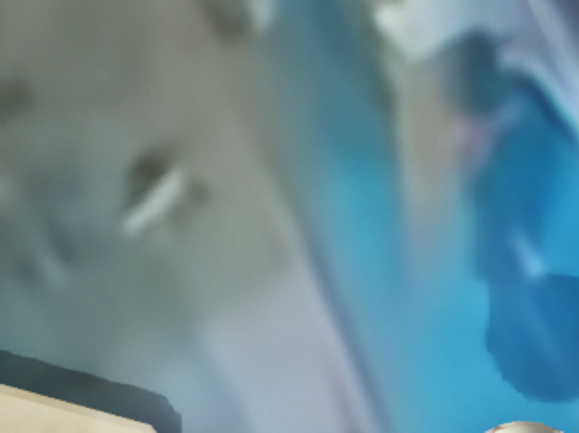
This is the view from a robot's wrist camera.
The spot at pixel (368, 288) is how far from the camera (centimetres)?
26 cm
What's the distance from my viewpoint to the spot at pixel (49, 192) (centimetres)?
27 cm
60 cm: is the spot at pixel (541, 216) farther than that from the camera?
No
